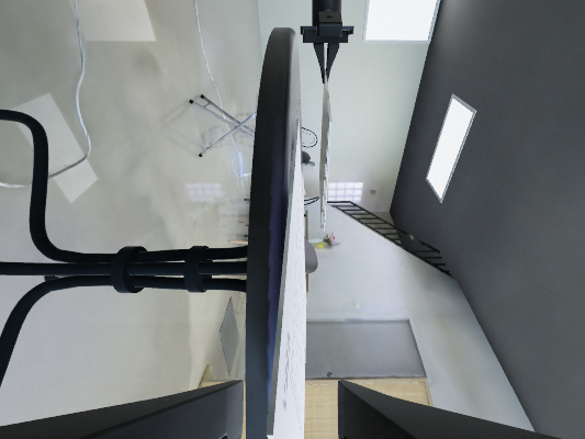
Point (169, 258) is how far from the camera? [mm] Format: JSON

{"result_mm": 502}

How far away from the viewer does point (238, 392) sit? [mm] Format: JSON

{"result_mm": 75}

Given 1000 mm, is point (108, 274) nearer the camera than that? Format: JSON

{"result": true}

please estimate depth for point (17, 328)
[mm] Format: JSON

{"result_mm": 495}

